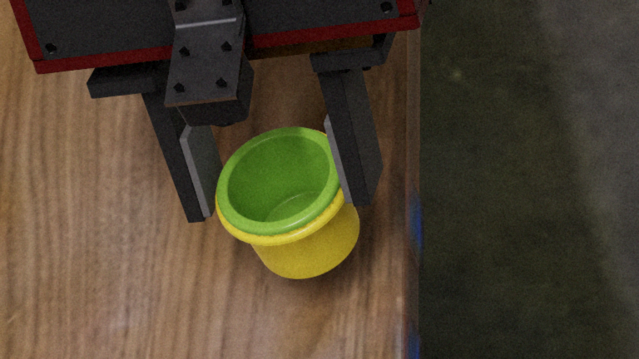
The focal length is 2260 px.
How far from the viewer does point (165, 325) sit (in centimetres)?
93.2

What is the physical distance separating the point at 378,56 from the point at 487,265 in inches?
36.59

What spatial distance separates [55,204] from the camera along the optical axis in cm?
99.3

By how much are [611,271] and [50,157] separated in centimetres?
79.9

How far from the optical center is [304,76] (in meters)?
0.996

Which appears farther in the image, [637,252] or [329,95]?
[637,252]

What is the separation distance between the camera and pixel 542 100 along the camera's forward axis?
1.578 m

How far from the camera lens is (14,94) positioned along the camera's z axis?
1043mm

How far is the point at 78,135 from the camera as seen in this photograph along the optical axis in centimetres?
101.5

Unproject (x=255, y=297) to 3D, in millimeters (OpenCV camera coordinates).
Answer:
(-26, 48, 928)

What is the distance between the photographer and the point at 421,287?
1.755 metres

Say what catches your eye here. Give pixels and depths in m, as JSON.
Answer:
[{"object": "small yellow green container", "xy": [313, 258], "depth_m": 0.875}, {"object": "small green yellow cup", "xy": [260, 186], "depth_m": 0.896}]

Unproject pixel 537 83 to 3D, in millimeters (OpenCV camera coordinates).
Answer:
(151, -66, 1564)

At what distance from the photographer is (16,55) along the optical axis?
3.476ft

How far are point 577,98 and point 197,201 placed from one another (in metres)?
0.743

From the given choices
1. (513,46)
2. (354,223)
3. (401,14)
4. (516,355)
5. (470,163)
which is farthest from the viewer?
(516,355)

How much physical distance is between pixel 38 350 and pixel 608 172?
2.522 ft

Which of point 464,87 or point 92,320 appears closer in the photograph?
point 92,320
